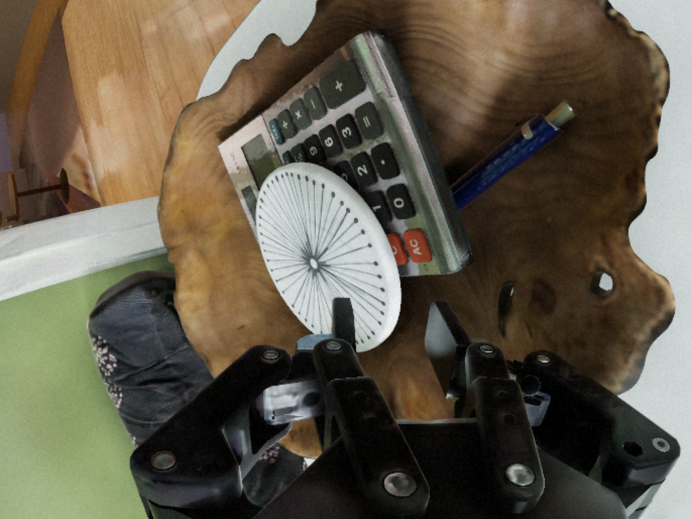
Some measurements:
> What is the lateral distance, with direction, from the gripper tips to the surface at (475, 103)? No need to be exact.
right 3 cm
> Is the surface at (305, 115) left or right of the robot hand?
left
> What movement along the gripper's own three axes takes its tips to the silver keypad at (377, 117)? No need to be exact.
left 1 cm, up 8 cm and forward 2 cm
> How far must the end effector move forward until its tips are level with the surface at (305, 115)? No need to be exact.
5 cm
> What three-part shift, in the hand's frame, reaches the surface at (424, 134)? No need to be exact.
right 1 cm, up 7 cm and forward 1 cm
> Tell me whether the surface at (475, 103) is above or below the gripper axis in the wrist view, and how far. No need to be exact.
up 9 cm
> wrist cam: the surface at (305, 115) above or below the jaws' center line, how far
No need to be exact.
up 8 cm
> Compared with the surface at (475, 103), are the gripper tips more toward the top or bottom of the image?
bottom
